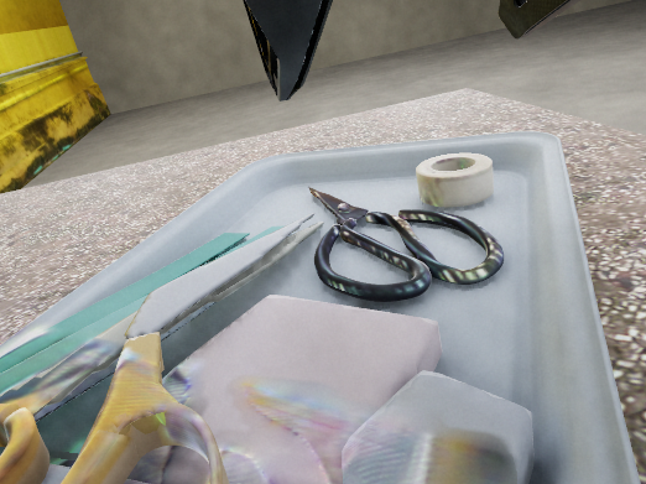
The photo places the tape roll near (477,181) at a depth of 26.7 centimeters.
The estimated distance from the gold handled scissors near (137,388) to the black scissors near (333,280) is 9.9 centimeters.
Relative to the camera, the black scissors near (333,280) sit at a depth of 21.7 centimeters.
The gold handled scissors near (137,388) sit 13.6 centimeters from the camera.
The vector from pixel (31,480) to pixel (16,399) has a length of 2.7 centimeters.
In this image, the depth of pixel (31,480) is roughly 13.1 centimeters.
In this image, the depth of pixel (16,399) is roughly 14.9 centimeters.
